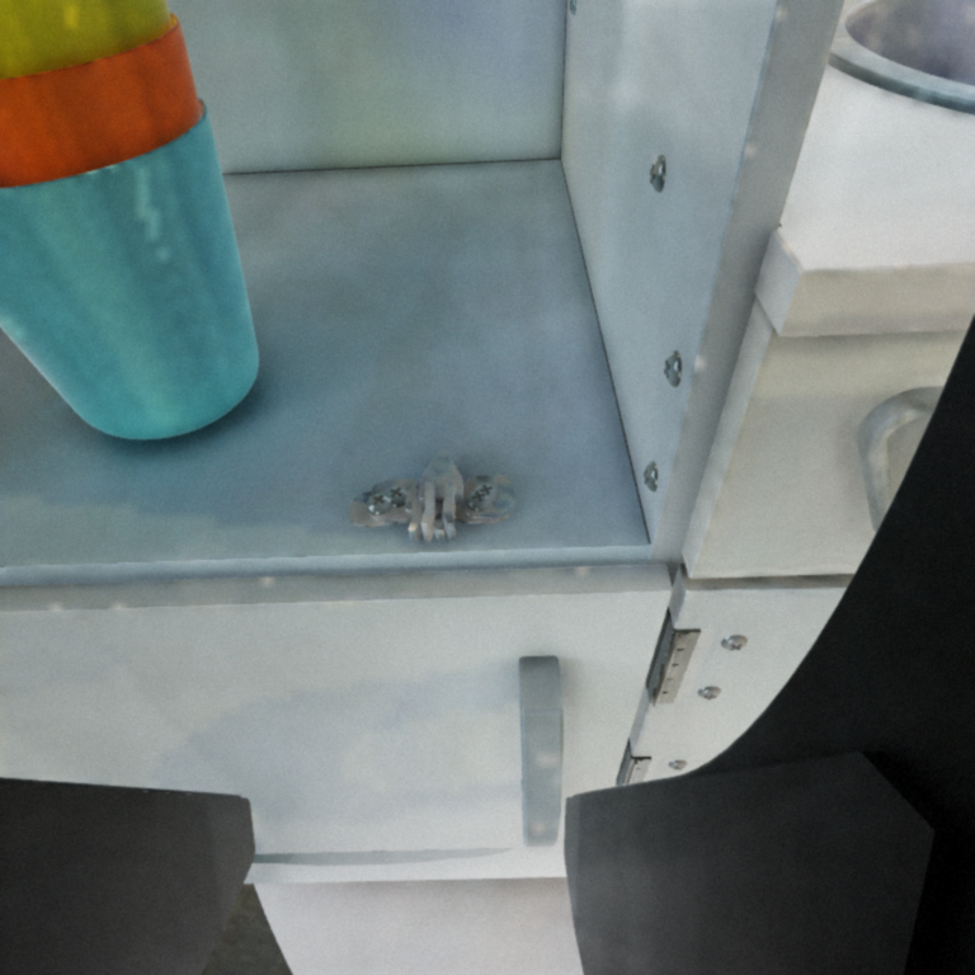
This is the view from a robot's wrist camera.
### how to center the jaws on the orange cup @ (60, 113)? left or right, up or down, how much
No need to be exact.
3 in left, 5 in up.

### In the wrist-mounted camera's picture, how far above or below the tool's aim does point (20, 394) appear? No need to be exact.
2 in up.

### Is point (768, 22) on the gripper's right or left side?
Right.

### In the wrist camera, up or down from the end effector centerline, how far is point (861, 194)? No need to be exact.
4 in up.

### Is point (20, 394) leftward or rightward of the gripper?
Left.

### Gripper frame: point (768, 22)'s up/down offset from the tool axis? No need to be exact.
5 in up.

### Left or right: which way must the jaws travel to line up with point (861, 194)?
Right.

